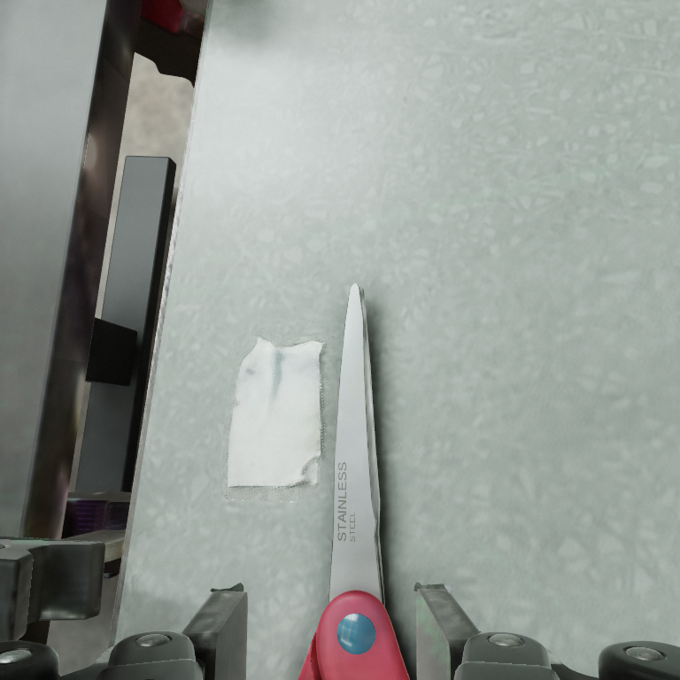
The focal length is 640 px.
Say the depth of the red scissors at (360,616). Report lengths in mm. approx. 158 millimeters
Say the depth of pixel (475,280). Report lengths in mm. approx. 176 millimeters
Say the depth of pixel (395,93). Report lengths in mm. approx. 187 millimeters
